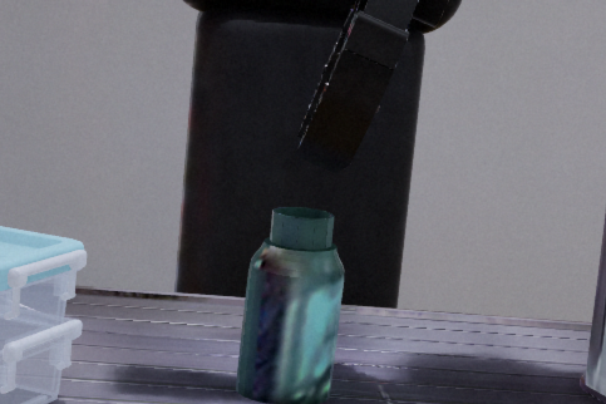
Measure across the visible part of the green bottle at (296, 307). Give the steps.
Real size ≈ 5.3 cm
Endpoints: (244, 301), (339, 312)
Apparent size = √((339 − 244)² + (312 − 301)²) = 96 px
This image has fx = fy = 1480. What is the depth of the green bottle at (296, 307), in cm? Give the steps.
Distance from the camera = focal length × real size / apparent size = 1480 × 5.3 / 96 = 81.7 cm
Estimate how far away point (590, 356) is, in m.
0.888
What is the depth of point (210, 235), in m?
1.154
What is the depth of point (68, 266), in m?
0.751
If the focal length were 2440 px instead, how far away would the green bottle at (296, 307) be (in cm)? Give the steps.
Distance from the camera = focal length × real size / apparent size = 2440 × 5.3 / 96 = 134.7 cm
